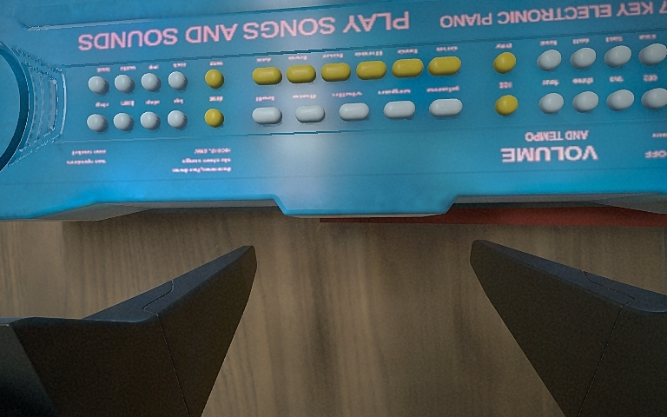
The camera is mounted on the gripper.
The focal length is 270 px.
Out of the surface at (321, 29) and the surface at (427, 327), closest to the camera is the surface at (321, 29).
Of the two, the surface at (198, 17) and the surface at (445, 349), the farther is the surface at (445, 349).
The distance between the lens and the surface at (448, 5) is 0.096 metres.
